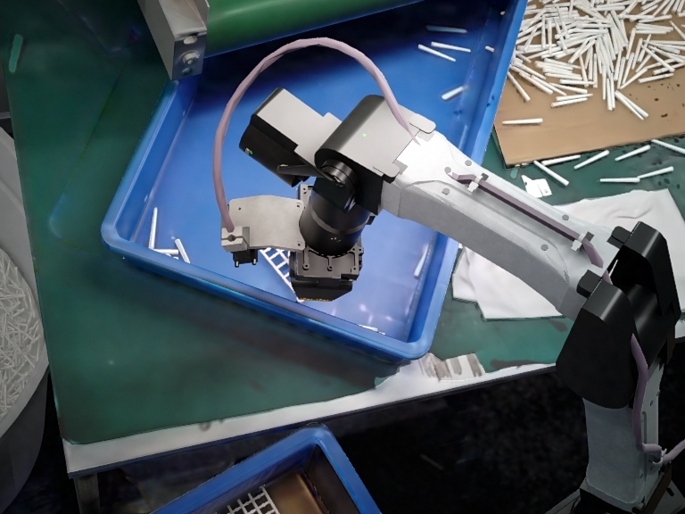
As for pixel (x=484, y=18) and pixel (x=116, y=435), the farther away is pixel (x=484, y=18).
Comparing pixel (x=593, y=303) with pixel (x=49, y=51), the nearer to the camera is pixel (x=593, y=303).
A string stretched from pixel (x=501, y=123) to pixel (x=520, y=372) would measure 0.32 m.
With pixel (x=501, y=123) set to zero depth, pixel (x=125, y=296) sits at -0.18 m.
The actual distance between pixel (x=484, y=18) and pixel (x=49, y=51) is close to 0.55 m.
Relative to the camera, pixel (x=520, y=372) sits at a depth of 1.24 m.
